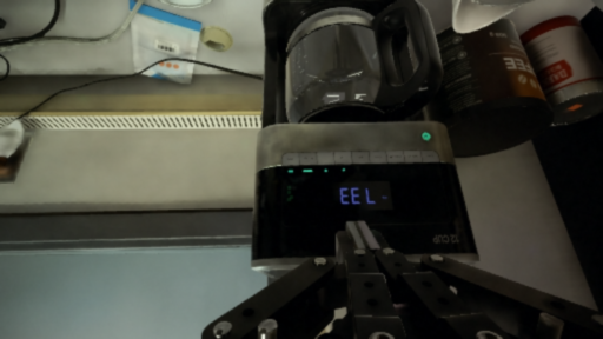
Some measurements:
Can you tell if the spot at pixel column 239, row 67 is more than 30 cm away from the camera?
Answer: Yes.
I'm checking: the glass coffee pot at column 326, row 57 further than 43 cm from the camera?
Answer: No.
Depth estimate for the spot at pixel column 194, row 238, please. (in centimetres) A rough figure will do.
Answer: 59 cm.
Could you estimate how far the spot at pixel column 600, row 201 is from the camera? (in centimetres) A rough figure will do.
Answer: 44 cm.
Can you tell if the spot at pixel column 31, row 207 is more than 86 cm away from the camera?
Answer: No.
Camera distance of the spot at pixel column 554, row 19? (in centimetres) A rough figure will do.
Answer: 44 cm.
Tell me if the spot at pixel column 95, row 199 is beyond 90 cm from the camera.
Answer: No.
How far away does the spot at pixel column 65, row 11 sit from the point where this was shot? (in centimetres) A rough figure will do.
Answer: 55 cm.
